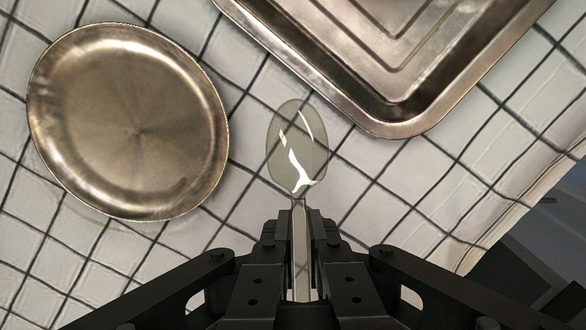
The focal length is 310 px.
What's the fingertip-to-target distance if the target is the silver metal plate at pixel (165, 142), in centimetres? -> About 13.0 cm.
